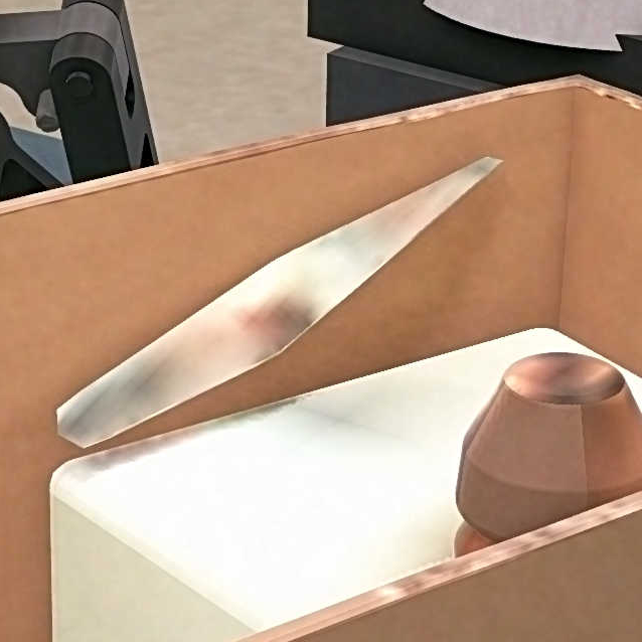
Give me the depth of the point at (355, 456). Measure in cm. 49.1 centimetres
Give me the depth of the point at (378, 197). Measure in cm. 52.5 centimetres
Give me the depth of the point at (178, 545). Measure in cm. 46.4 centimetres
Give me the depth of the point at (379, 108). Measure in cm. 101.9 centimetres
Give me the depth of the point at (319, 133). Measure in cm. 51.5 centimetres
